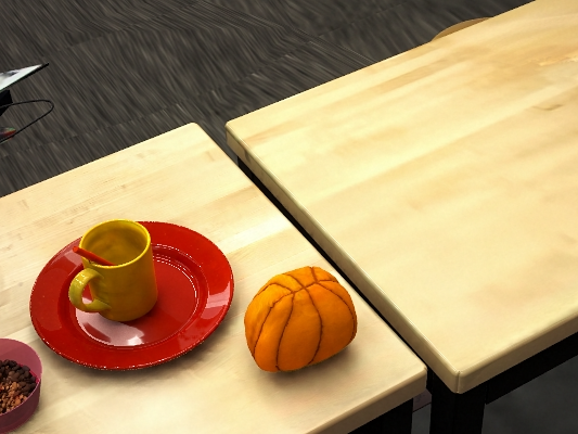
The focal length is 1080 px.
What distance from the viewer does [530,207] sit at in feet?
4.883

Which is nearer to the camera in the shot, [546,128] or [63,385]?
[63,385]

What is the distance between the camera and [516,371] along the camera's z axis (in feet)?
4.508

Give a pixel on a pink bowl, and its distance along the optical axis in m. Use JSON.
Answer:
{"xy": [16, 415], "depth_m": 1.222}

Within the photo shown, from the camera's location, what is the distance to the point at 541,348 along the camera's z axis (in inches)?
52.87

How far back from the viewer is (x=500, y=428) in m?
2.367

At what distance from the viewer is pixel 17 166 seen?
10.169 feet

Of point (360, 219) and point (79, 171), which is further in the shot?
point (79, 171)

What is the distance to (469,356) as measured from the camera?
1299mm

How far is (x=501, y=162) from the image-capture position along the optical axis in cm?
156.3

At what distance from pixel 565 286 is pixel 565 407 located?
3.636ft

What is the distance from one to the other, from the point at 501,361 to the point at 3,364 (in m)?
0.601

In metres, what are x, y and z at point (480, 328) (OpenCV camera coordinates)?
(0.237, 0.137, 1.331)

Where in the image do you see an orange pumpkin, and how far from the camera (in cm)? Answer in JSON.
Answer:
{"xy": [280, 310], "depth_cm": 122.2}

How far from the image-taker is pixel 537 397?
242.1 cm

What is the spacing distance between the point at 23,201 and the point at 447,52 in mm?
727

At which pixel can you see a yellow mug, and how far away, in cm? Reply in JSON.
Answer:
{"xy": [127, 280], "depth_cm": 130.5}

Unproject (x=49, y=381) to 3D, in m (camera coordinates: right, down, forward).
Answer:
(-0.289, 0.198, 1.298)

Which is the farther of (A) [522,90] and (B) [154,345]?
(A) [522,90]

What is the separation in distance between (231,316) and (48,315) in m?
0.230
